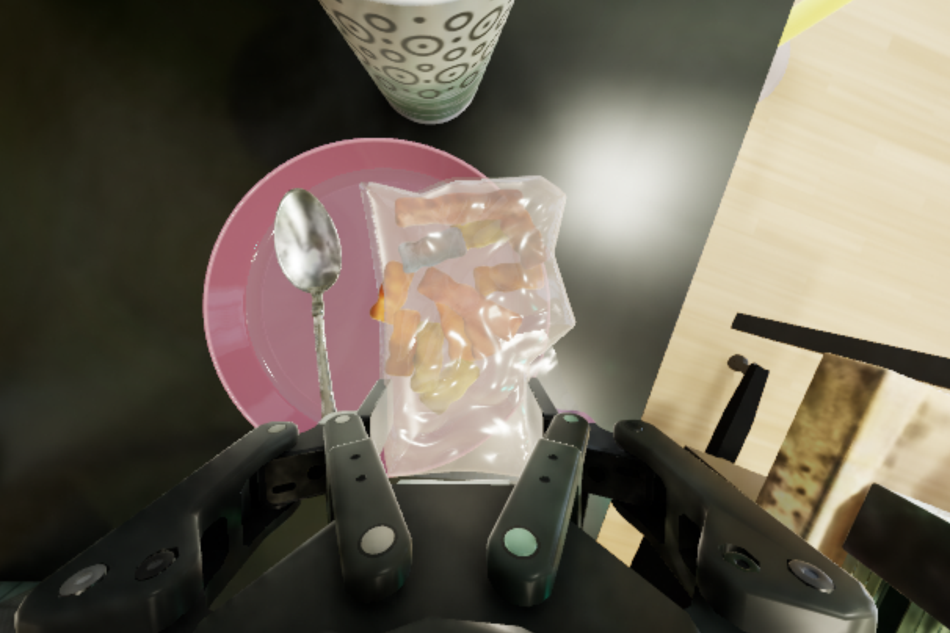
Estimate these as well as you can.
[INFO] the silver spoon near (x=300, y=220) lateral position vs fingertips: left 9.1 centimeters
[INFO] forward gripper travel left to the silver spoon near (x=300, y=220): 3.0 centimeters
